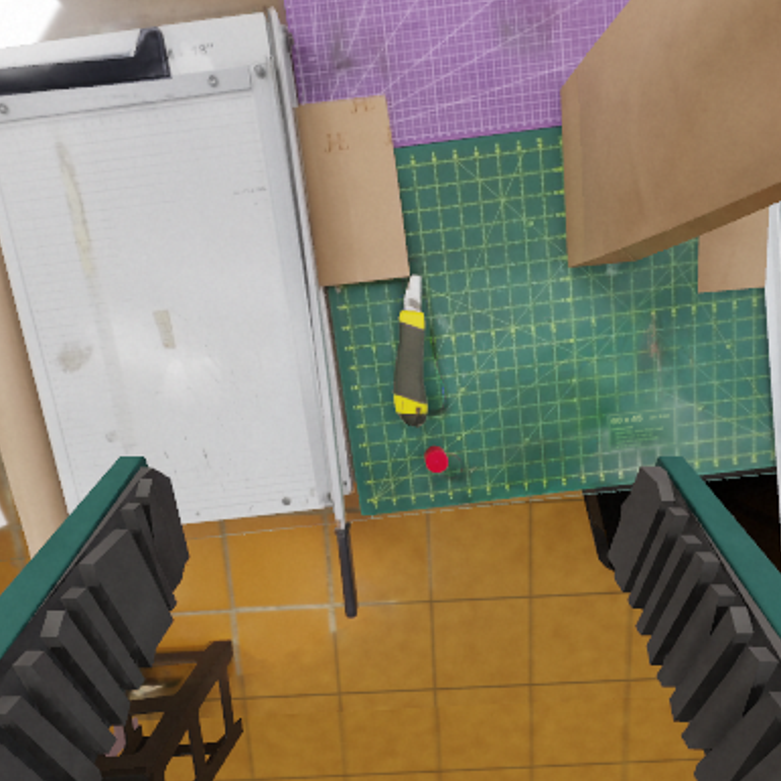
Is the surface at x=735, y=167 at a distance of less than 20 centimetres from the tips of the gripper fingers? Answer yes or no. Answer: no
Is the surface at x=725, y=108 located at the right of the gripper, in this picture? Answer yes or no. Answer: yes
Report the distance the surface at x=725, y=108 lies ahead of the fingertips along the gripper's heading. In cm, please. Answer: 29.2
